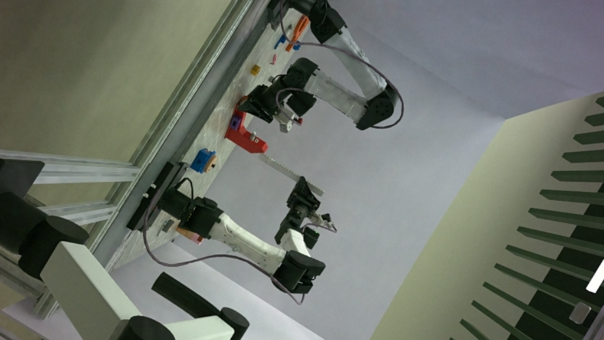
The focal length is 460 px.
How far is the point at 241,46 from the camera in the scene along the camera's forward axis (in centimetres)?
108.8

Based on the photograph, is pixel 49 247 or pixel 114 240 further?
pixel 114 240

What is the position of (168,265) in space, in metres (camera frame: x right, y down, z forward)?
(-0.313, 0.223, 1.079)

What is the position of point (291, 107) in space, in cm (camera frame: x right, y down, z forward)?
(-3.0, -18.2, 133.4)

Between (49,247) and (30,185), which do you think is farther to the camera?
(30,185)

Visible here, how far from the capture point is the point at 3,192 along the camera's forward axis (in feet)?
1.659

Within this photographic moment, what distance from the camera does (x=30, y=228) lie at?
19.47 inches

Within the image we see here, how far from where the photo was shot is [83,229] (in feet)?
1.757

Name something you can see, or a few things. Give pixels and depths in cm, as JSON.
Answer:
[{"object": "tan disc", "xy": [206, 164], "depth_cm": 135.8}, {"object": "notched strip", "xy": [261, 157], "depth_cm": 160.8}]

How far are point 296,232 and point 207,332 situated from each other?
89.9cm

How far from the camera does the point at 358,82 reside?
122.8cm

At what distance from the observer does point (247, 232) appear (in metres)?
1.191

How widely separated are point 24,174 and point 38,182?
0.061 metres

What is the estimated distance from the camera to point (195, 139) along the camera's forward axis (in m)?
1.213

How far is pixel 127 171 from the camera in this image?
34.11 inches

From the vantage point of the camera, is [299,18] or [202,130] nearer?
[202,130]

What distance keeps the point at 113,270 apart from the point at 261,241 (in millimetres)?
434

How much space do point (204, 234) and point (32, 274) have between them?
2.209ft
